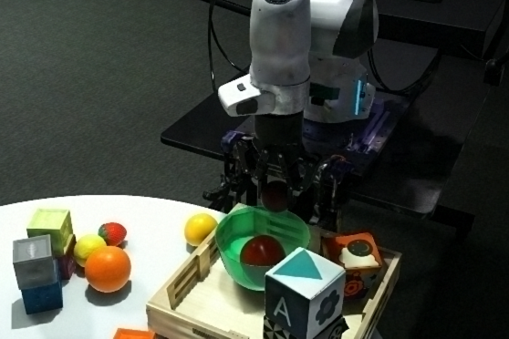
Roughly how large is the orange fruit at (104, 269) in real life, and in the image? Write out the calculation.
Real size ≈ 7.1 cm
Endpoints: (84, 269), (131, 269)
Apparent size = 131 − 84 = 47 px
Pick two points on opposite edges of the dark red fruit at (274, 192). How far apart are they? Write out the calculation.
Real size ≈ 5.1 cm
Endpoints: (274, 180), (274, 213)
Apparent size = 213 − 180 = 33 px
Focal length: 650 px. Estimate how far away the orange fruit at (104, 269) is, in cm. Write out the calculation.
Depth = focal length × real size / apparent size = 650 × 7.1 / 47 = 98.2 cm
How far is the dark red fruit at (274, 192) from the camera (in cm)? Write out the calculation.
Depth = focal length × real size / apparent size = 650 × 5.1 / 33 = 100.5 cm
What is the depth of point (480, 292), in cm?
206.9
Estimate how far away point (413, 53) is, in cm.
177.7
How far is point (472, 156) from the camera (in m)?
2.775
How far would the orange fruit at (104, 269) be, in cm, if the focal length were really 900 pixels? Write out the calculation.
Depth = focal length × real size / apparent size = 900 × 7.1 / 47 = 136.0 cm
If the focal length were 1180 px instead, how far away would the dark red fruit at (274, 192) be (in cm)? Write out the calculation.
Depth = focal length × real size / apparent size = 1180 × 5.1 / 33 = 182.4 cm
